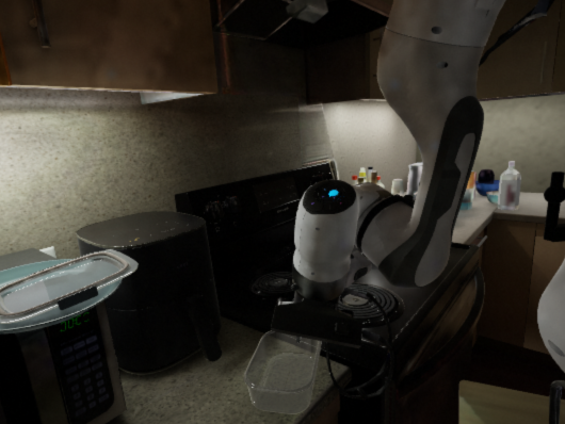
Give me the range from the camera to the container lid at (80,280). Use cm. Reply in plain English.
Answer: Close to 54.5 cm.
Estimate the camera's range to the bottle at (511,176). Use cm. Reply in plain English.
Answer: 192.0 cm.
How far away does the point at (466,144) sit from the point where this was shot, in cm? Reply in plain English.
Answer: About 41.1 cm from the camera.
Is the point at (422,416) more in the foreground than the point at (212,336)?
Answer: No
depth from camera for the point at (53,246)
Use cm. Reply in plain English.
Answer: The point at (53,246) sits about 84.8 cm away.
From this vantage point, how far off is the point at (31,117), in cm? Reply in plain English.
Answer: Around 79.2 cm.
